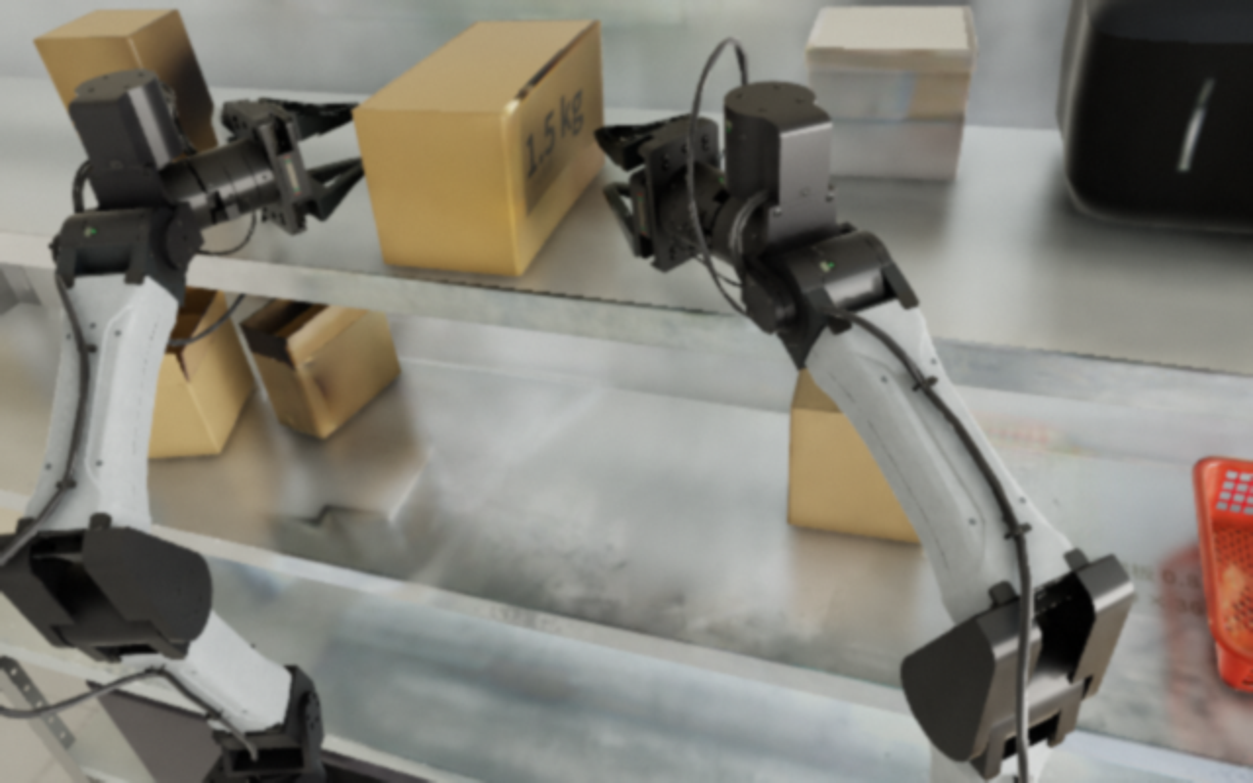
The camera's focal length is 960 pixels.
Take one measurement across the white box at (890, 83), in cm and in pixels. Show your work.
True span ≈ 16.3 cm
Edges: (890, 6), (890, 178)
Span in the image = 178 - 6 = 172 px
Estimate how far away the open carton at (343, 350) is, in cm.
126.8
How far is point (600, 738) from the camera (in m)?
1.350
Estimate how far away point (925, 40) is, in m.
0.815
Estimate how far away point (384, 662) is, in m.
1.483
